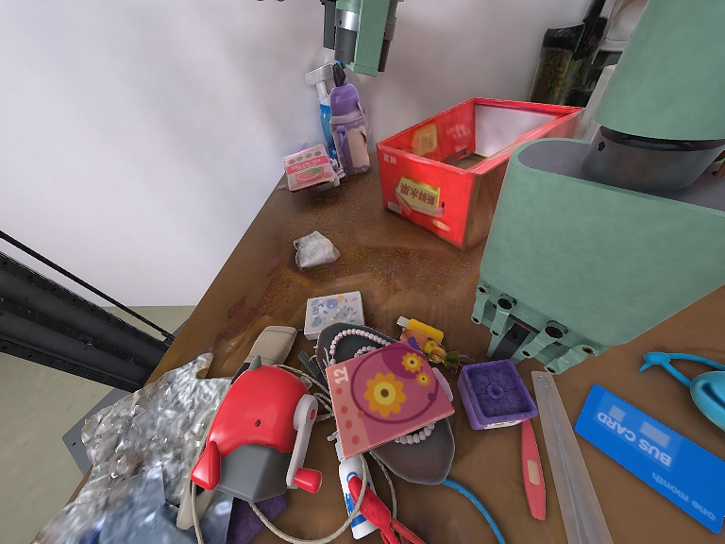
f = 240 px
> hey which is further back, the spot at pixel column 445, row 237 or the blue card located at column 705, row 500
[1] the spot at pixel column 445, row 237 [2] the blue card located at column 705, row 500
1
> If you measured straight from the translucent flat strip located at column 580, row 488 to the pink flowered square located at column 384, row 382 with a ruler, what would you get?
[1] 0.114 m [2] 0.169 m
2
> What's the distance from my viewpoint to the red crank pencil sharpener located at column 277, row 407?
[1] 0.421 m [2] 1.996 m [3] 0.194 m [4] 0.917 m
3
